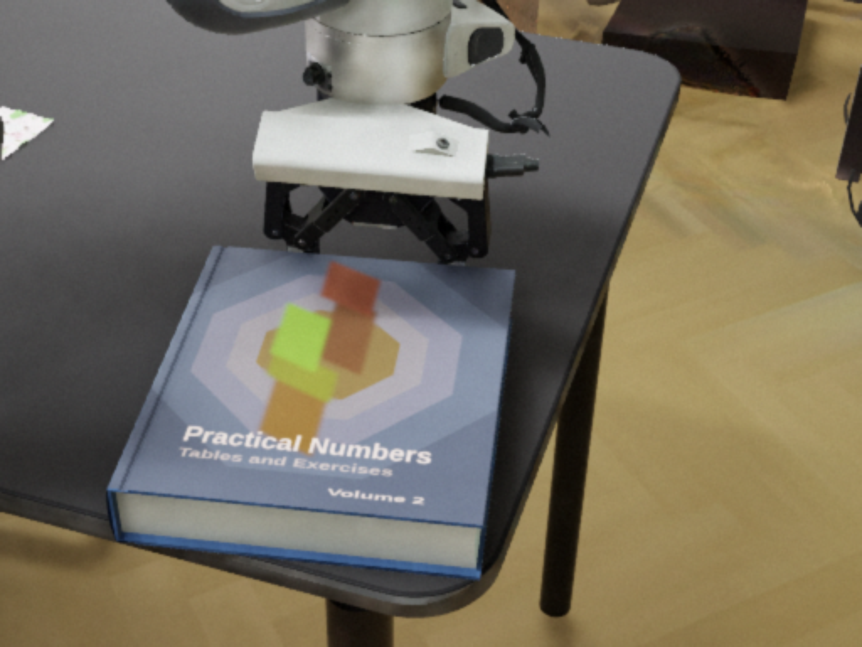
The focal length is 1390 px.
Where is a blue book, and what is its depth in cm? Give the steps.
Pixel: (335, 452)
Opposite edges: (151, 389), (499, 425)
Size in the image = sqrt((499 - 151)^2 + (425 - 389)^2) = 350 px
True size ≈ 20.7 cm
Distance from the camera = focal length * true size / size in the image = 1390 * 20.7 / 350 = 82.2 cm
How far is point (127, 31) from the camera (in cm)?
129.0
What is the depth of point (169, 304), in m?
0.96
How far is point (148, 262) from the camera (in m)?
1.00
